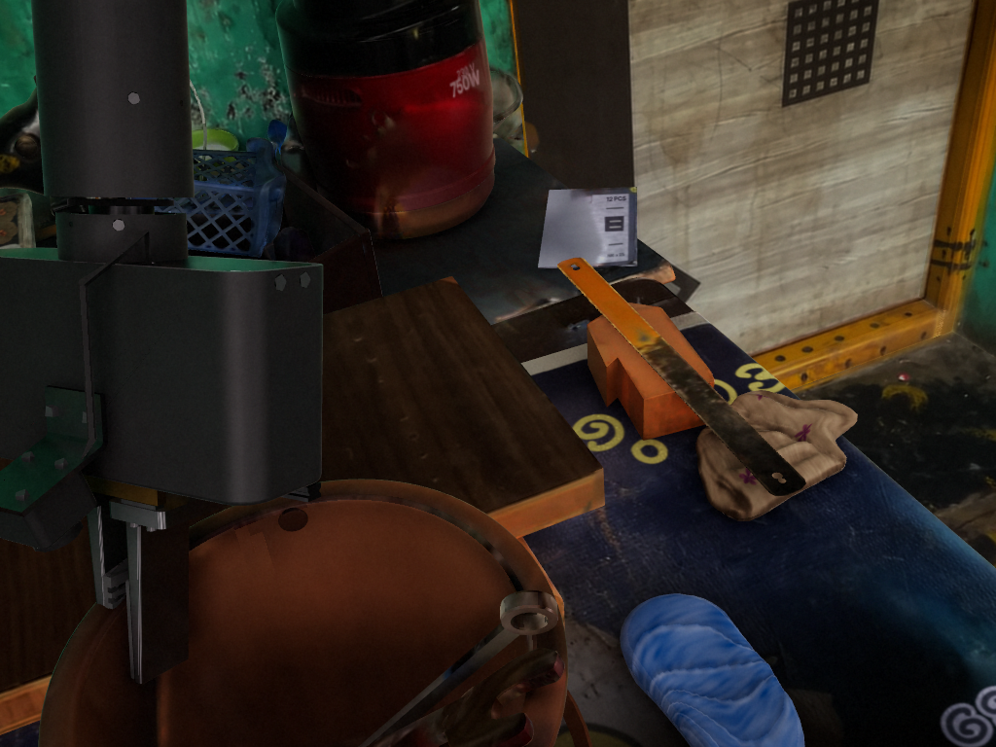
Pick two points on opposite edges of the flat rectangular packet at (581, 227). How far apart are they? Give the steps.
Physical size ≈ 9.1 cm
Endpoints: (543, 228), (637, 226)
Apparent size = √((637 - 543)² + (228 - 226)²) = 94 px
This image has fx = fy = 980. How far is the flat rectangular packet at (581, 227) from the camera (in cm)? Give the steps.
Distance from the camera = focal length · physical size / apparent size = 980 · 9.1 / 94 = 94.9 cm
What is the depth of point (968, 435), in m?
1.80
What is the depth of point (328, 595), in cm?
41.6
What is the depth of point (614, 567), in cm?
61.5
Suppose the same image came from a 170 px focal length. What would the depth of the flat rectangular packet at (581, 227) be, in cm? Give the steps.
Distance from the camera = focal length · physical size / apparent size = 170 · 9.1 / 94 = 16.5 cm
